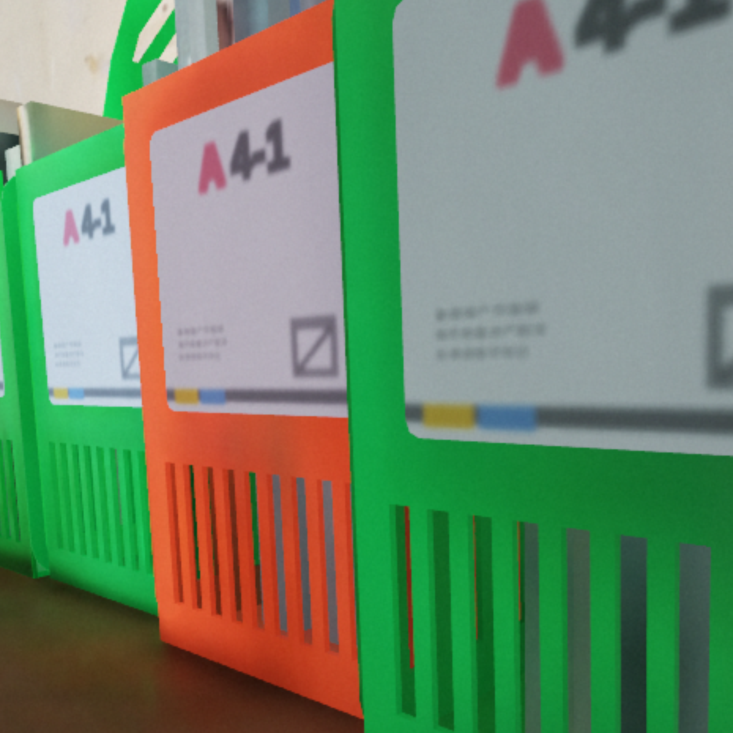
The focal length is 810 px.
So is the orange file holder at pixel (275, 295) further from the camera than 80 millimetres, would you say?
Yes.
Estimate the camera's range to the point at (680, 317).
Along the camera's viewing axis, the point at (680, 317) is 100 millimetres out.
In this picture, how far from the camera is the point at (642, 651)?
Judging by eye, the point at (642, 651) is 117 millimetres from the camera.
